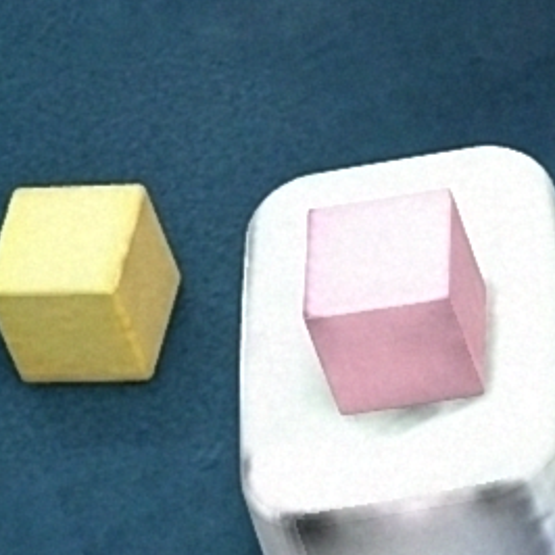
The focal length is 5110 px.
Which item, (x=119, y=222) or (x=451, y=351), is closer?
(x=451, y=351)

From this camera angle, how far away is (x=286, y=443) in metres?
2.37

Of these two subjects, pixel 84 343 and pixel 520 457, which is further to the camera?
pixel 84 343

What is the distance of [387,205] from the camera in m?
2.36

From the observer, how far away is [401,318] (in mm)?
2321

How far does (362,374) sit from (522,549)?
109 mm

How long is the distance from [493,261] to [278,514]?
0.552ft

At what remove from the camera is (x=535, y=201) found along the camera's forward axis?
2436 mm

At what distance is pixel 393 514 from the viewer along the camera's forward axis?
7.670ft

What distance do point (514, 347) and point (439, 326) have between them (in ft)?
0.21

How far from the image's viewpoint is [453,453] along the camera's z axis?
234.0cm

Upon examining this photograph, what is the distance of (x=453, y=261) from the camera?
2.33 metres

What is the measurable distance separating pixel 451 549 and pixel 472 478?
0.138ft

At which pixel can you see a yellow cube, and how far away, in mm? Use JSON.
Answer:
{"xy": [86, 320], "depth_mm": 2526}

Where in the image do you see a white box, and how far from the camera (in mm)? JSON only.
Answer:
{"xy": [376, 505], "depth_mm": 2337}

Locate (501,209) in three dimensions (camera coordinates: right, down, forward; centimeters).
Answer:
(10.7, -3.2, 243.8)

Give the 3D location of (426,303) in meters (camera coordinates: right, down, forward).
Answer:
(0.067, 0.012, 2.313)

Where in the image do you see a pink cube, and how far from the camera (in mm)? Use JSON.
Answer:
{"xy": [374, 288], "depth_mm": 2323}

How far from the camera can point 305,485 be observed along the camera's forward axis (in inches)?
92.58

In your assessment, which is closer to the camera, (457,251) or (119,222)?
(457,251)
